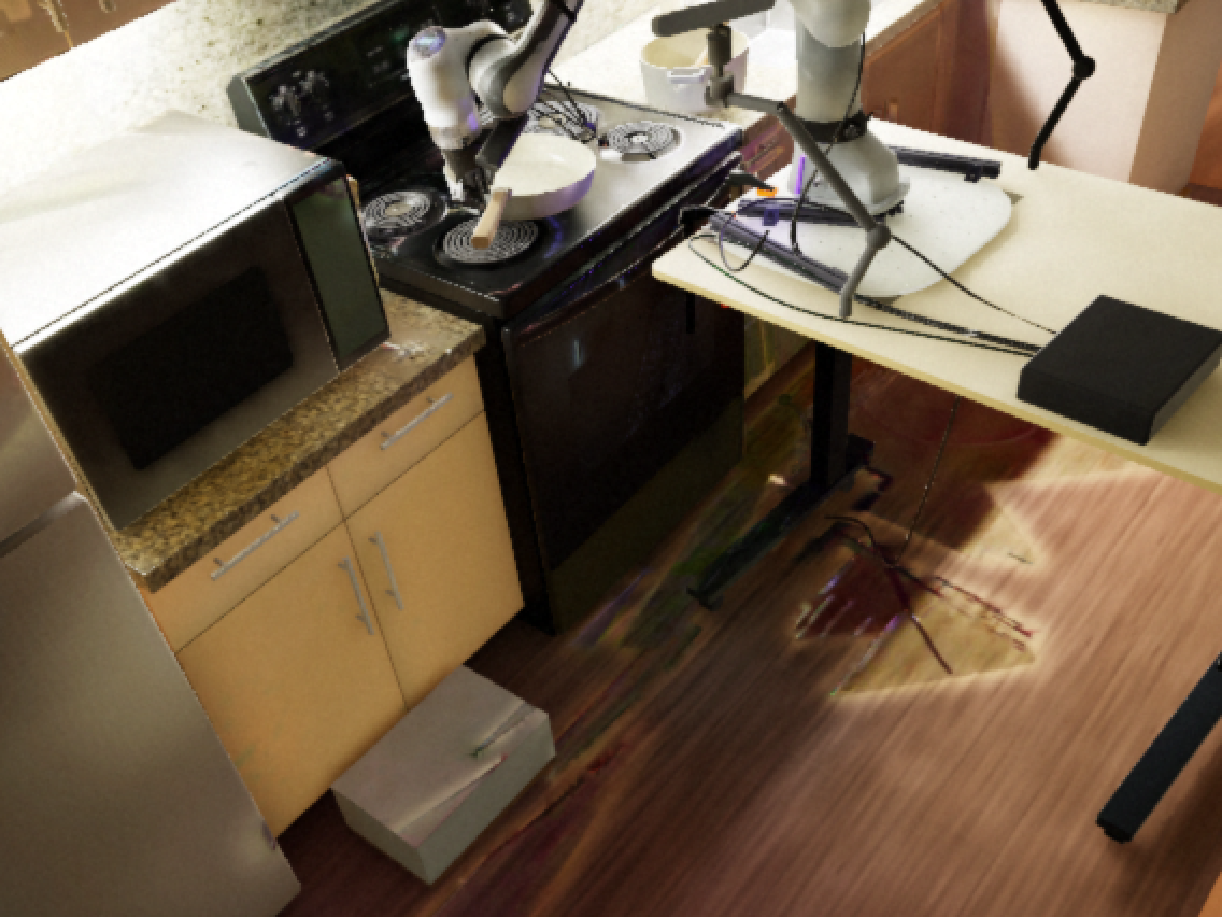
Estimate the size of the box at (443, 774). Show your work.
Actual span ~ 41.5 cm
Edges: (373, 845), (520, 698)
Apparent span = sqrt((520 - 373)**2 + (845 - 698)**2) = 208 px
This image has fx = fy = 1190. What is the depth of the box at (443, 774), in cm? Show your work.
Distance from the camera = focal length * actual span / apparent span = 1190 * 41.5 / 208 = 237.4 cm
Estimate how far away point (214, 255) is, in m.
1.790
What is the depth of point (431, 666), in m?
2.527
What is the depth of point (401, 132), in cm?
252.3
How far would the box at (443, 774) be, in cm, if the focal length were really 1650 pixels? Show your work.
Distance from the camera = focal length * actual span / apparent span = 1650 * 41.5 / 208 = 329.2 cm
